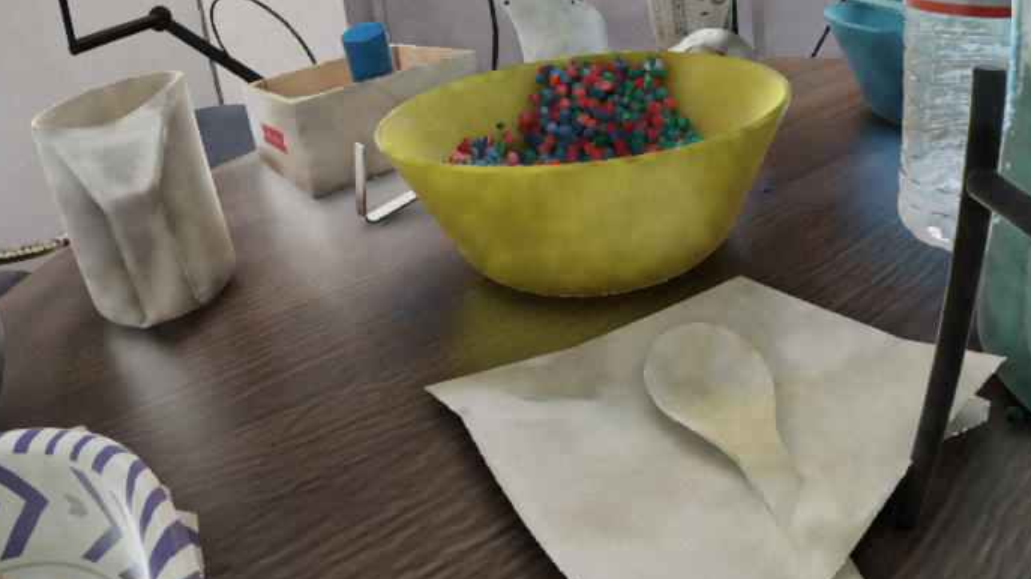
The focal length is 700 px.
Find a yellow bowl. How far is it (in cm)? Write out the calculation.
Position in the image: (521, 210)
Edge pixels: (417, 196), (766, 153)
Span in the image = √((766 - 417)² + (196 - 153)²) = 352 px
Real span ≈ 12.8 cm
Depth = focal length × real span / span in the image = 700 × 12.8 / 352 = 25.5 cm
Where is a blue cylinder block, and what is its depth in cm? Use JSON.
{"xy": [363, 38], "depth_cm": 41.2}
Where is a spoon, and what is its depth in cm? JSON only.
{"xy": [698, 383], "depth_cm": 20.7}
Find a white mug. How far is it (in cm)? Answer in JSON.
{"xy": [143, 174], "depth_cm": 24.0}
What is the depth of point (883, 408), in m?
0.162
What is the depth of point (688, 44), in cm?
47.3
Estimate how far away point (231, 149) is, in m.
1.842
